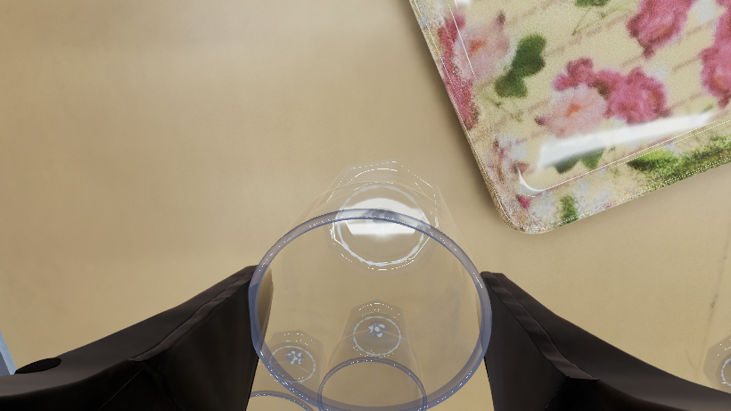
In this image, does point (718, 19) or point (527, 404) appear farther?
point (718, 19)

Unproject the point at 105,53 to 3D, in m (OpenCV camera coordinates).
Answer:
(-0.150, -0.088, 0.293)

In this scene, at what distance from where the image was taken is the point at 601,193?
11.48 inches

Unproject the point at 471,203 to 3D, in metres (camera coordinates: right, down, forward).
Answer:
(0.067, -0.001, 0.313)

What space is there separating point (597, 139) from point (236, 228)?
23.0 cm

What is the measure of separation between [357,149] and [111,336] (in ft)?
0.738

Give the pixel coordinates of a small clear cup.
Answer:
(414, 317)

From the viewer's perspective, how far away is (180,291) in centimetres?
35.4

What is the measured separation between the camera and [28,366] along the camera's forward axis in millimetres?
76

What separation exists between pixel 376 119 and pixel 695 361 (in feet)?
0.924

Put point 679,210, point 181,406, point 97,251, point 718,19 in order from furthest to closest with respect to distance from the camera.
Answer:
point 97,251
point 679,210
point 718,19
point 181,406

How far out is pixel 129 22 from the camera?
0.285m

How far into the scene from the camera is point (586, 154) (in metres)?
0.292

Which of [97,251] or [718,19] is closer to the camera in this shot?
[718,19]

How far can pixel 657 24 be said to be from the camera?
26.0 centimetres

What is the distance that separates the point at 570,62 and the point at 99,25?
0.868ft

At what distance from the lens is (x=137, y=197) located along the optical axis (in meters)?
0.328

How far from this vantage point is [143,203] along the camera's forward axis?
32.9 cm
